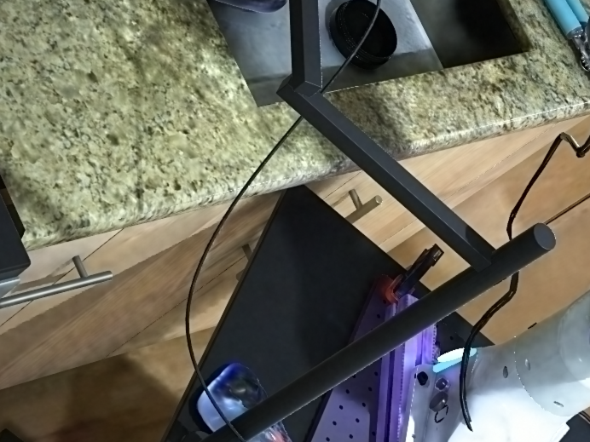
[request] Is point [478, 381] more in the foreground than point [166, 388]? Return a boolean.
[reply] True
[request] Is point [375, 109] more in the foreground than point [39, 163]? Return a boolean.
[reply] False
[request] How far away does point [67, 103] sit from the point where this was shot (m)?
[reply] 2.31 m
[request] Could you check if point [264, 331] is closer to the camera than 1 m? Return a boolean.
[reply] False
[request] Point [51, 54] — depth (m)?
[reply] 2.32 m
